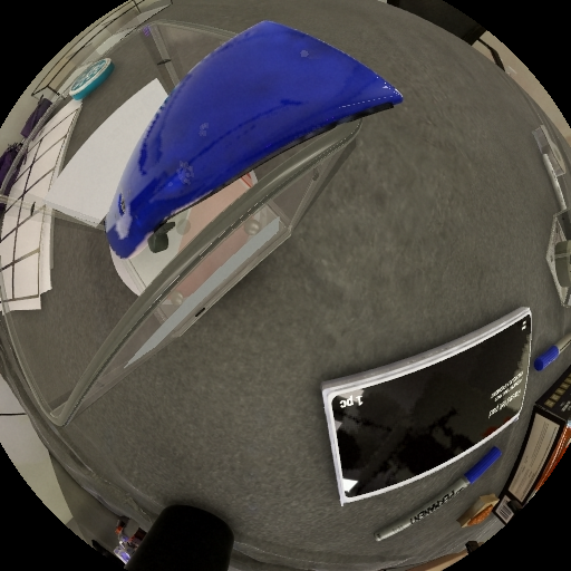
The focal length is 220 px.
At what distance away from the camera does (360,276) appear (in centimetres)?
13.1

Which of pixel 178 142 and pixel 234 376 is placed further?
pixel 234 376

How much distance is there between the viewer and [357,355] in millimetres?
128

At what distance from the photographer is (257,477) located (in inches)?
5.08

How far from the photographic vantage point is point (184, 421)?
13.1 centimetres

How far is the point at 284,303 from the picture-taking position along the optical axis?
0.130 metres

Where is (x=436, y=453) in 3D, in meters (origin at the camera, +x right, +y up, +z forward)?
(0.113, -0.126, 0.107)

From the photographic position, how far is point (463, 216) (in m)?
0.127

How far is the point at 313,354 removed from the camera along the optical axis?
129mm

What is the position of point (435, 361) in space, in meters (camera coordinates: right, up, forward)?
(0.091, -0.046, 0.110)

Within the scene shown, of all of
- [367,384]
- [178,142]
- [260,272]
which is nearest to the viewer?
[178,142]

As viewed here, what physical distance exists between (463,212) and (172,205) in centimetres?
18.4

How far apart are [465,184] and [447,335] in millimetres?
121

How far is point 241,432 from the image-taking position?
13.0 centimetres

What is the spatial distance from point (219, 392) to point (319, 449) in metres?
0.083

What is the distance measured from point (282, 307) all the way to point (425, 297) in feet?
0.308

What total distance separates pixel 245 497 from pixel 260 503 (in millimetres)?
14

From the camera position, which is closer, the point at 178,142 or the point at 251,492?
the point at 178,142

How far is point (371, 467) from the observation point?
0.109 m

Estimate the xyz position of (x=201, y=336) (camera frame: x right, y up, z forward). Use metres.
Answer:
(-0.053, -0.032, 0.131)

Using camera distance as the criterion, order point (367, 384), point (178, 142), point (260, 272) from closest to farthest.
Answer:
point (178, 142)
point (367, 384)
point (260, 272)

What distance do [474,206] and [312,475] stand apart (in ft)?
0.802
